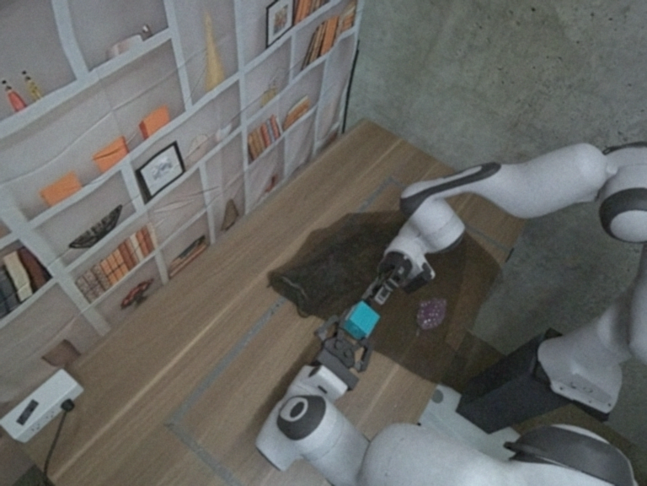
**Question:** From where the camera stands, is the teal cube located at x=360, y=316 or point x=513, y=286 closer?
**Answer:** The teal cube located at x=360, y=316.

**Question:** How far back from the lens is the white power outlet box located at x=66, y=390?
**Answer:** 88.9 cm.

**Question:** Point x=515, y=8 — depth?
**Answer:** 112.1 cm.

**Question:** Is point x=518, y=380 more than 60 cm from where the picture was taken?
**Answer:** Yes.

**Question:** Tell me which of point x=360, y=167 and point x=289, y=416 is more distant from the lens.
**Answer:** Point x=360, y=167.

**Question:** Which is nearer in depth, point x=32, y=288 or point x=424, y=131?
**Answer:** Point x=32, y=288.

